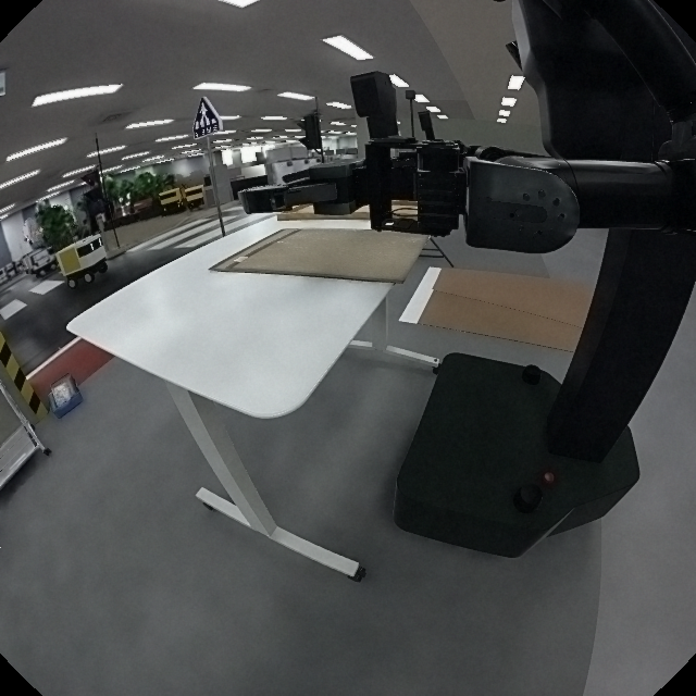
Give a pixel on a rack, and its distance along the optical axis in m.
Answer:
(32, 451), 1.022 m

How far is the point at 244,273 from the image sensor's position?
58.2 centimetres

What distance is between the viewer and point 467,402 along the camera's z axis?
0.886 meters

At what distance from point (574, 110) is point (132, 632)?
1.648m

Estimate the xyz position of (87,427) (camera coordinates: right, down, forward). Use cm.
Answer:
(-143.4, 44.0, 130.7)

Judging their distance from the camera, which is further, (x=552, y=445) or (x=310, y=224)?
(x=310, y=224)

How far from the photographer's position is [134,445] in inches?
48.13

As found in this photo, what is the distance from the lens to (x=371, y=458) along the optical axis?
114.4 cm

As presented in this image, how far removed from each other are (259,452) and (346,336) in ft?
3.261

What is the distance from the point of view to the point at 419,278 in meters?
2.489

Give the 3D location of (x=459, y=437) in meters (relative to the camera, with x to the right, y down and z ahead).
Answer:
(0.294, 0.236, 0.784)

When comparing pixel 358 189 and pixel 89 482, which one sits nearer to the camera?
pixel 358 189

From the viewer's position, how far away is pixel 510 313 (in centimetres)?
193.7

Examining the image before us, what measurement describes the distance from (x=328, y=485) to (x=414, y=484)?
46.8 cm

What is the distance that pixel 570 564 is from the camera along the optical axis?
2.188 feet

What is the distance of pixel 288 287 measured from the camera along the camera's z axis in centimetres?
50.4

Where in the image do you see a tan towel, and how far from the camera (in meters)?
(297,256), 0.627 meters

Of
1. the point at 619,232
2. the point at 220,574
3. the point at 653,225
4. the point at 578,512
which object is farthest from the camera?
the point at 220,574

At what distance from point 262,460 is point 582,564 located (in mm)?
1221
